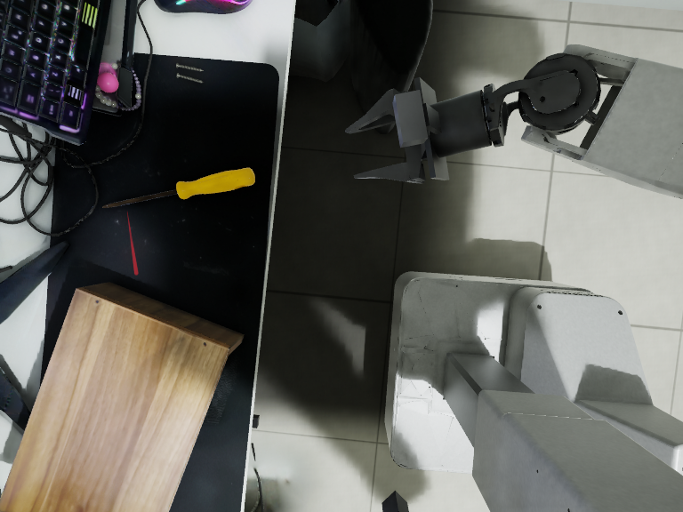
Along the camera's viewing axis, the brown wooden box seen at column 100, row 380 is 547 millimeters out.
The depth of the brown wooden board seen at column 163, row 314 is 571 millimeters.
Seen from the camera, the yellow screwdriver seen at column 229, row 177 lies at a depth of 584 millimeters.
The brown wooden box seen at column 100, row 380 lies at a distance from the yellow screwdriver seen at column 229, row 177 of about 306 millimeters.
The distance between the camera and the spot at pixel column 562, row 67 comes out to 385 millimeters.
Between the spot at pixel column 85, row 337 and the brown wooden board seen at column 163, row 314, the distance is 94 millimeters.
